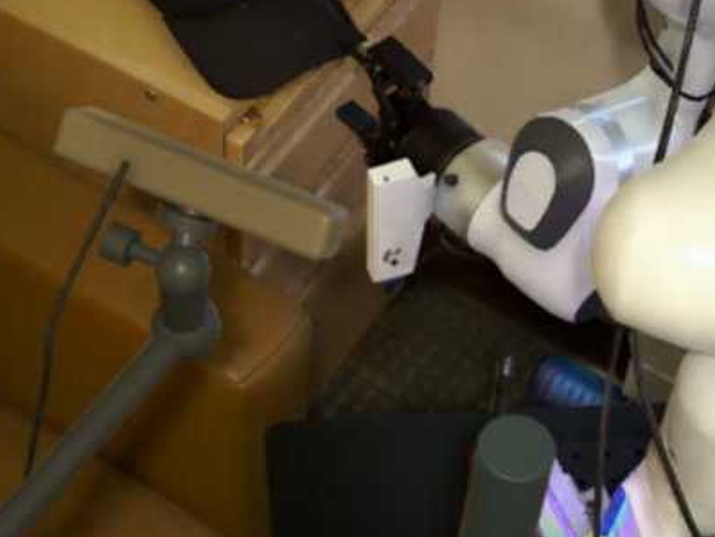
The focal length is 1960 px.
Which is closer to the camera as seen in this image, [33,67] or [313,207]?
[313,207]

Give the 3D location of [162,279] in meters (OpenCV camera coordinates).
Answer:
(-0.108, 0.006, 1.092)

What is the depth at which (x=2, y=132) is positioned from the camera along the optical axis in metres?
1.827

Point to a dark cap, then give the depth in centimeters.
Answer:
(270, 11), 182.1 centimeters

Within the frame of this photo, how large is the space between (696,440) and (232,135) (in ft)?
2.227

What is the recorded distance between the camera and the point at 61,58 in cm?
186.4

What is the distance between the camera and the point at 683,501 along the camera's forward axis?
4.191ft

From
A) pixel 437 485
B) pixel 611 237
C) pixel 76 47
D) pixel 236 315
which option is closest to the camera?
pixel 611 237

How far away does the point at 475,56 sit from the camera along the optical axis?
90.12 inches

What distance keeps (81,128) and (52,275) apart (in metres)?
0.633

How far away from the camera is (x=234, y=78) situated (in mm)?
1812

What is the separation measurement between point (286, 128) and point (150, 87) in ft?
0.471

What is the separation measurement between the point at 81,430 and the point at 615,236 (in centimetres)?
33.0

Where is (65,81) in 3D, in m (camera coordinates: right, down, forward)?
(-0.280, -0.179, 1.888)

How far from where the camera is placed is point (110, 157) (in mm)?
1109

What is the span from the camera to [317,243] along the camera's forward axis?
3.513 feet

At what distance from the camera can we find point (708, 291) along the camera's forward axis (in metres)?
1.138

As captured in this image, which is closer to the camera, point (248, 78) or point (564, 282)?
point (564, 282)
